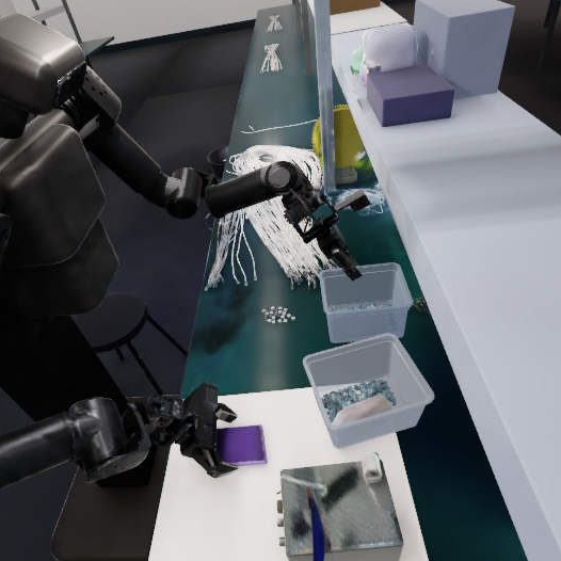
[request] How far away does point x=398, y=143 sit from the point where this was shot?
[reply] That's 0.840 metres.
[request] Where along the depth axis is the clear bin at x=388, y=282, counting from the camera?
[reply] The clear bin at x=388, y=282 sits about 1.075 metres away.
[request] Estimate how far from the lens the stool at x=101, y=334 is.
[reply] Maybe 1.521 metres.
